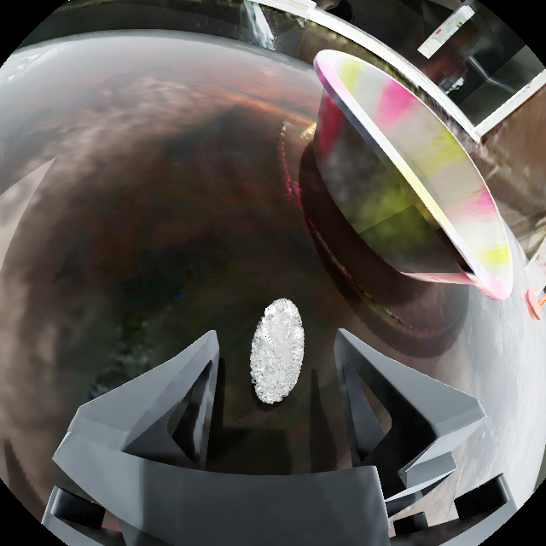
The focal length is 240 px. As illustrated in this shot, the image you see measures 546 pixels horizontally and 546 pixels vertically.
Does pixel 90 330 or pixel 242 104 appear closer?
pixel 90 330

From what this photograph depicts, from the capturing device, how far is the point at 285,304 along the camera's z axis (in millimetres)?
128

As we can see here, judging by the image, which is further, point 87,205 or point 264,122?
point 264,122

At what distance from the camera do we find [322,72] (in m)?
0.115

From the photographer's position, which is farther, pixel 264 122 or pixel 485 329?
pixel 485 329

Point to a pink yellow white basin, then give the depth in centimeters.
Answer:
(446, 229), 10.1 centimeters

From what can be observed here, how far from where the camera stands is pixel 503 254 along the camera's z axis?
0.180 meters

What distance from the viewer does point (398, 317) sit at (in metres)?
0.204

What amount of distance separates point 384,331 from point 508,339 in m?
0.475

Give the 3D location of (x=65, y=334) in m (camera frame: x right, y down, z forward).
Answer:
(-0.131, 0.039, 0.104)

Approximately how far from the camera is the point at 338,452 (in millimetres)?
141

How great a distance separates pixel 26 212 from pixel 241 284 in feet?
0.624

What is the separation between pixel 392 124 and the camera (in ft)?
0.896

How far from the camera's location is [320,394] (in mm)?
153

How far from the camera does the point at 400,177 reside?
10.1cm

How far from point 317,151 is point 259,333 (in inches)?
6.62

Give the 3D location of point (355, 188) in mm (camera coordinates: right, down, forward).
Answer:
(60, -61, 156)
